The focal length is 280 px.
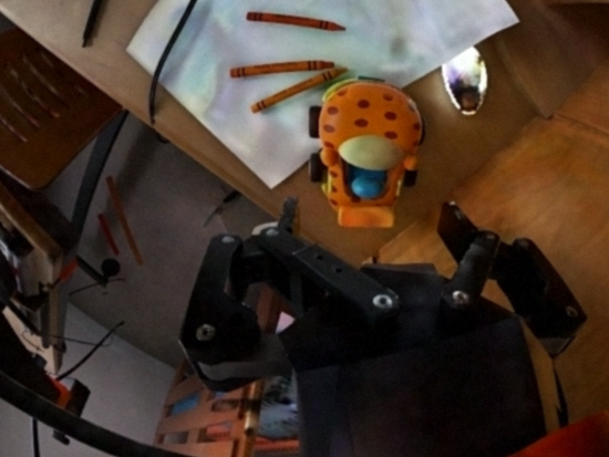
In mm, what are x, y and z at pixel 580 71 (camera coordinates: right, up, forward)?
(274, 162, 146)

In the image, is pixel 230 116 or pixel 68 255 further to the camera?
pixel 68 255

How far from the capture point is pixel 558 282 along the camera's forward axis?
0.078 metres

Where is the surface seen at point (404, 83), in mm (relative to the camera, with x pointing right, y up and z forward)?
(85, 127, 208)

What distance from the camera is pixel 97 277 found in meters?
1.258

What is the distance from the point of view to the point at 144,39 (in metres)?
0.192

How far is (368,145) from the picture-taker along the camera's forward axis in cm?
18.5

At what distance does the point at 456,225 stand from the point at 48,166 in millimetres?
488

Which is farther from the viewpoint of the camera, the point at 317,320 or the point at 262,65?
the point at 262,65

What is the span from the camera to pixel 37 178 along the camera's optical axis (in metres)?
0.261

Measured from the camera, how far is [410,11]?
16.1cm

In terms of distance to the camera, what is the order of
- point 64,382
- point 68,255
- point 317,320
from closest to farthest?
point 317,320 < point 64,382 < point 68,255

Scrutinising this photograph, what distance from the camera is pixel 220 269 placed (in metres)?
0.095

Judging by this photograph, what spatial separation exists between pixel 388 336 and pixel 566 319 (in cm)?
6.8

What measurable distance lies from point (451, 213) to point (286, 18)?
7.54 inches

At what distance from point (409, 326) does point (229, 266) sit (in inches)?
2.50

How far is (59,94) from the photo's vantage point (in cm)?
33.0
